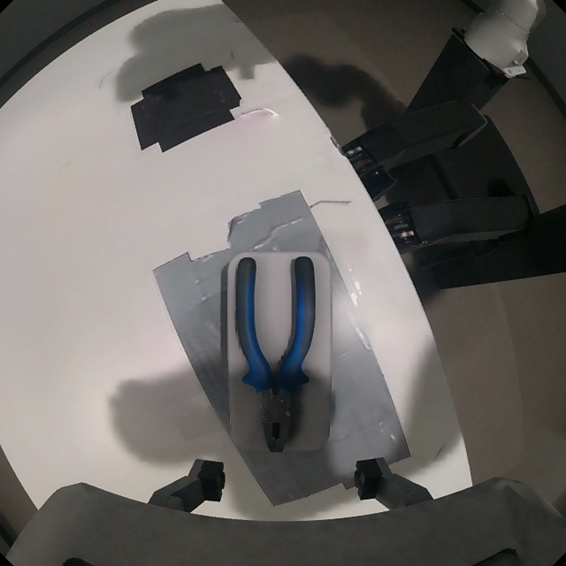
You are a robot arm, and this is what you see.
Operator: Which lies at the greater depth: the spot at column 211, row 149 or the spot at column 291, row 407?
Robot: Of the two, the spot at column 211, row 149 and the spot at column 291, row 407, the farther is the spot at column 211, row 149.
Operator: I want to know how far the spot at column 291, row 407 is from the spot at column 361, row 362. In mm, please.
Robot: From the spot at column 291, row 407 to the spot at column 361, row 362 it is 94 mm.
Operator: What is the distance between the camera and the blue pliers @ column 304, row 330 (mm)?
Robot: From the lens, the blue pliers @ column 304, row 330 are about 182 mm away.
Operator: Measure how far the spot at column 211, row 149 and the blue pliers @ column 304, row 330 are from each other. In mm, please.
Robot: The vector from the spot at column 211, row 149 to the blue pliers @ column 304, row 330 has a length of 225 mm.
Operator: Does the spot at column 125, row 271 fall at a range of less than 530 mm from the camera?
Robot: yes
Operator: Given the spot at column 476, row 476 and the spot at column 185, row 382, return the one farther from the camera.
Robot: In this photo, of the spot at column 476, row 476 and the spot at column 185, row 382, the more distant one is the spot at column 476, row 476.
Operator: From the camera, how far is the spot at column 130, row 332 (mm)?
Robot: The spot at column 130, row 332 is at a depth of 253 mm.
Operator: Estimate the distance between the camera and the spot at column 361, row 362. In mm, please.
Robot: The photo places the spot at column 361, row 362 at a depth of 252 mm.
